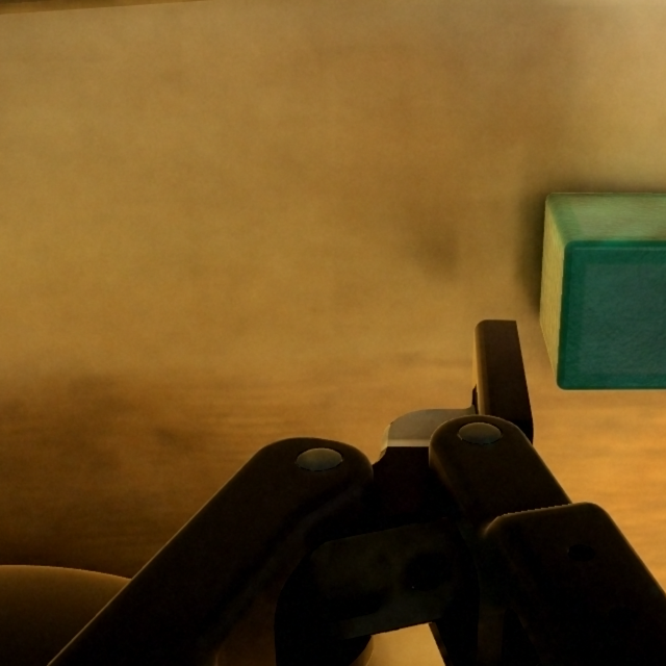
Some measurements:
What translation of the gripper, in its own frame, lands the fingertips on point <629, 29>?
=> right by 0.2 centimetres, up by 4.9 centimetres and forward by 3.7 centimetres
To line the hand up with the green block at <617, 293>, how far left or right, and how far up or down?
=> left by 0.2 centimetres and up by 1.0 centimetres
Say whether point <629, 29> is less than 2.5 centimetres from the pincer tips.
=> nope
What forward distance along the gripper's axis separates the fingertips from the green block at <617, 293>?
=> 0.8 centimetres
